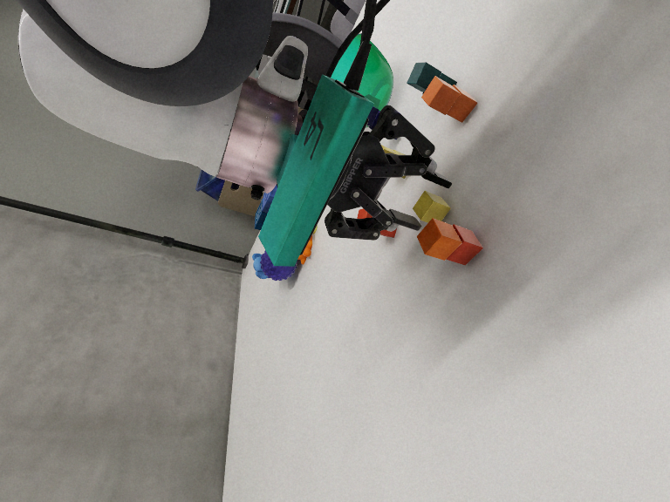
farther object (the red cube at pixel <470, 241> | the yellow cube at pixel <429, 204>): The yellow cube.
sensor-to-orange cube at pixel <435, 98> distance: 363 millimetres.
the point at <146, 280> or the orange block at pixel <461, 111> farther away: The point at <146, 280>.
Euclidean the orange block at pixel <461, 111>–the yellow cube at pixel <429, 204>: 114 millimetres.
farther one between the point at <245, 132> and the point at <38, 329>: The point at <38, 329>.
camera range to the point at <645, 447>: 186 millimetres.
